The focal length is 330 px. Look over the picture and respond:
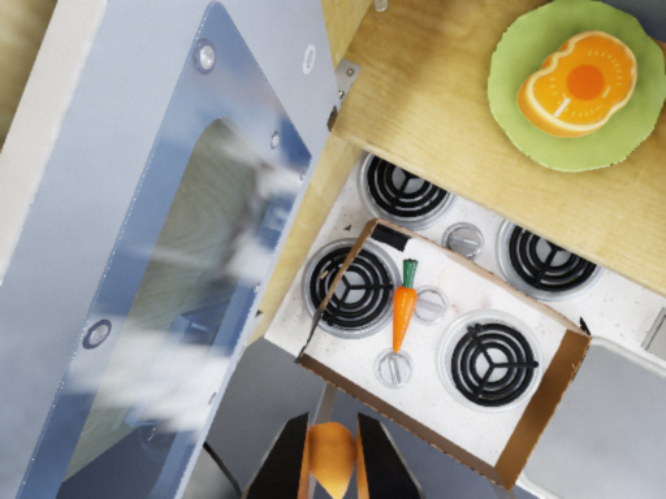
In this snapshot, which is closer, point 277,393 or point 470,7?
point 470,7

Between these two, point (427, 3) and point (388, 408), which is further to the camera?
point (388, 408)

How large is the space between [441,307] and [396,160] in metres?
0.272

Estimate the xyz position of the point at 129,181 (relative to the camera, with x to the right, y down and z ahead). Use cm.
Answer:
(-4.3, -1.4, 6.9)

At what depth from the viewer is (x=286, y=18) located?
0.103 m

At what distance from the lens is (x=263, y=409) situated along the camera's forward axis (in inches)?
42.75

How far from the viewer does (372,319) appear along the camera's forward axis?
0.433 metres

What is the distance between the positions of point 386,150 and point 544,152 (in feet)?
0.301

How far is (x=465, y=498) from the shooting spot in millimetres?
1013

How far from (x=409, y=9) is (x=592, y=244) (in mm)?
185

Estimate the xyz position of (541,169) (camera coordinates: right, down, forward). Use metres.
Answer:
(0.127, -0.049, 0.198)

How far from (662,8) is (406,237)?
0.959 ft

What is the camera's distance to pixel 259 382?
1.090 metres

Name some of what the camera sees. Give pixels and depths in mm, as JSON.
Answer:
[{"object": "orange toy fruit slice", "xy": [595, 69], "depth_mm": 181}, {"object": "orange toy carrot", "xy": [402, 295], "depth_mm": 411}]

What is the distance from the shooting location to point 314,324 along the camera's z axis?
41.3 centimetres

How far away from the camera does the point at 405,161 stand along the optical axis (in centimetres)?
20.7

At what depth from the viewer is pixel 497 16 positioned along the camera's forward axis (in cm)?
20.4
